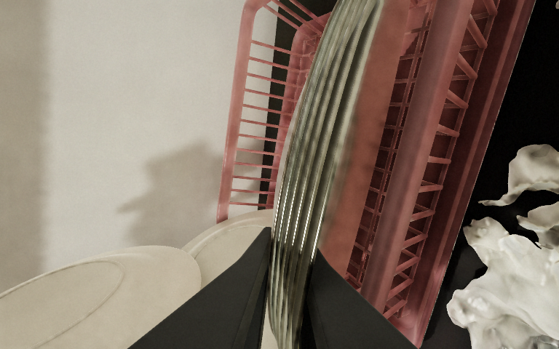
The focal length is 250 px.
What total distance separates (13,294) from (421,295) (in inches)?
15.05

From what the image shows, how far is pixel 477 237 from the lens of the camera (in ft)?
0.63

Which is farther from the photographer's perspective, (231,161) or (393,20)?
(231,161)

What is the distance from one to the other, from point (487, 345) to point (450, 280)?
5.7 centimetres

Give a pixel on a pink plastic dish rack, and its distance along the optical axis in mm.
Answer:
(404, 196), 144 mm

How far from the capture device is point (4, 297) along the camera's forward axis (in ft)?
0.75

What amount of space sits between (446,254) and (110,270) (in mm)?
307

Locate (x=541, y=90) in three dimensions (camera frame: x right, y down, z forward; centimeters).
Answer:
(18.8, -6.0, 18.1)

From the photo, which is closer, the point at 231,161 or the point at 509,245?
the point at 509,245

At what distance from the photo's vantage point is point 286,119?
438 millimetres

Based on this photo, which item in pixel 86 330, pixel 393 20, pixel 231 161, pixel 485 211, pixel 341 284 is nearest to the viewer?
pixel 341 284

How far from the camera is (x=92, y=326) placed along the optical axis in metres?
0.18

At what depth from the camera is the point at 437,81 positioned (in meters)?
0.13

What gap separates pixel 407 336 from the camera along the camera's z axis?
0.808ft

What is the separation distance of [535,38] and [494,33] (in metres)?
0.03

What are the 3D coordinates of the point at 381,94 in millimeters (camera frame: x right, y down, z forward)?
(90, -70, 221)

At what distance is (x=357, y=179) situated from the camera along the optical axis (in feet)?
0.83

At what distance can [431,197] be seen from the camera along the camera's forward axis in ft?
0.79

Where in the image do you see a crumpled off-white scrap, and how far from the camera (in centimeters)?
(533, 166), 16.7 centimeters
